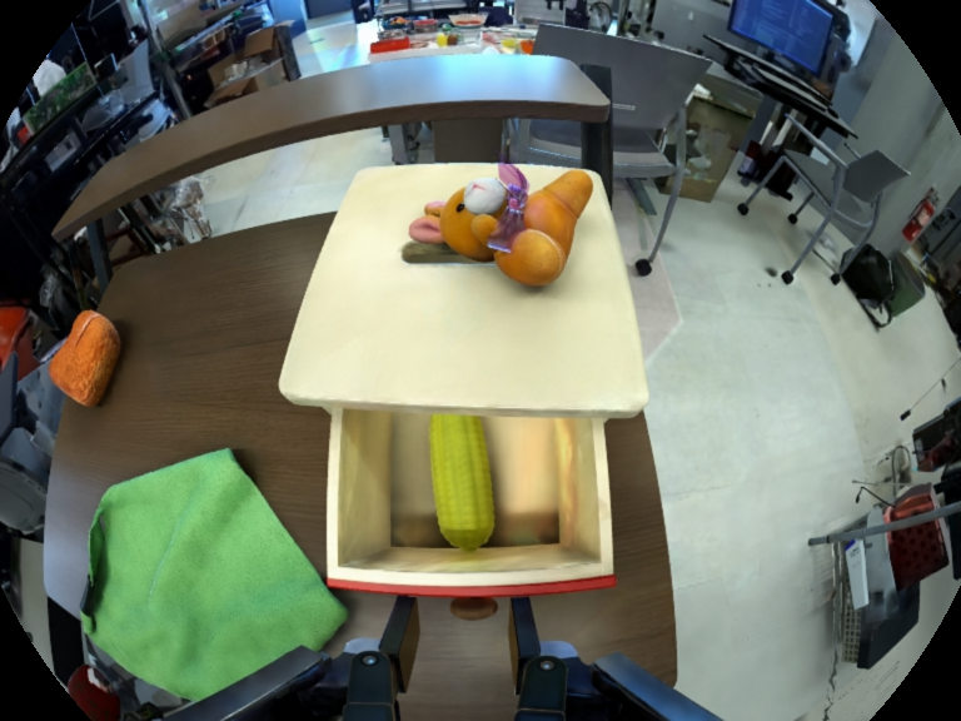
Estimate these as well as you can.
<question>Sideways and up-down adjustment to point the claw at the green cloth at (x=177, y=620)? I need it in mm. Answer in a sentence.</question>
<answer>Depth aside, aligning with the green cloth at (x=177, y=620) needs a move of 215 millimeters to the left and 85 millimeters down.</answer>
<question>In which direction and by how much should the end effector translate sideways to align with the point at (x=179, y=318)? I need it in mm. Answer in a sentence.</question>
<answer>The sideways correction needed to align the end effector with the point at (x=179, y=318) is 301 millimeters to the left.</answer>
<question>In the wrist view, how should the gripper be shifted to sit in line with the point at (x=471, y=239)? I need it in mm. Answer in a sentence.</question>
<answer>Pointing the fingers straight at the point at (x=471, y=239) calls for a shift of 3 millimeters to the right and 152 millimeters up.</answer>
